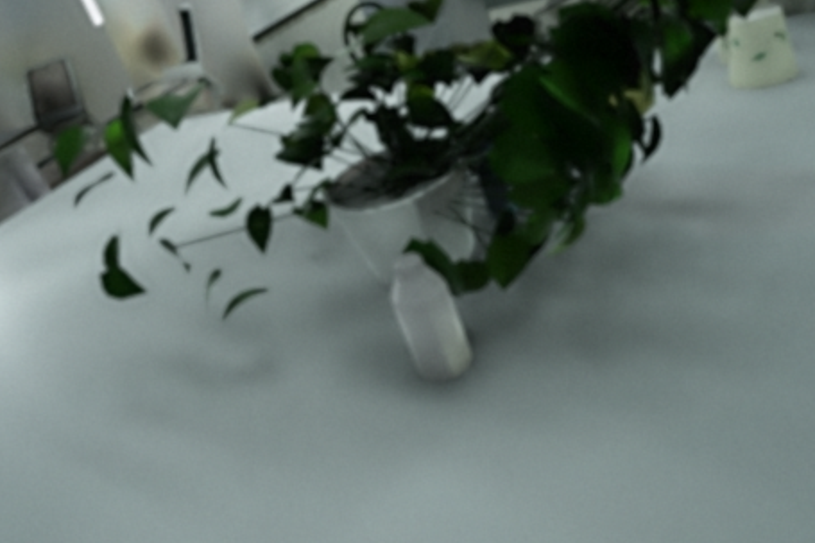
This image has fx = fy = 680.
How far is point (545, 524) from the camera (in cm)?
43.0
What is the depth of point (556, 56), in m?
0.53
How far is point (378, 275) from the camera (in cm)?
74.4
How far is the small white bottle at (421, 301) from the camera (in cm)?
59.7
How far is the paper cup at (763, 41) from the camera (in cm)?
84.6
